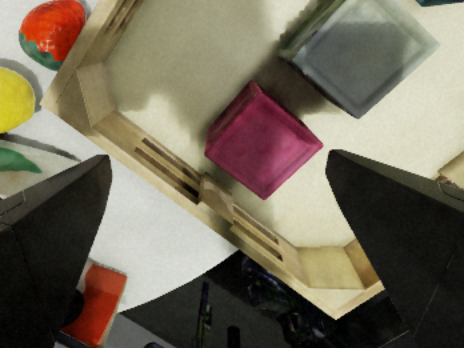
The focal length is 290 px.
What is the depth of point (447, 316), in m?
0.063
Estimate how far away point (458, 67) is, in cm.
20.7
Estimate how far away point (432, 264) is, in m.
0.066
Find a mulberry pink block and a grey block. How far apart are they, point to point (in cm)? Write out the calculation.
Mulberry pink block: pixel (272, 132), depth ≈ 18.4 cm
Grey block: pixel (371, 31), depth ≈ 15.6 cm
Gap in the image plane ≈ 6.9 cm
Depth gap = 18.4 - 15.6 = 2.8 cm
Distance = √(gap in the image plane² + depth gap²) = √(6.9² + 2.8²) = 7.4 cm
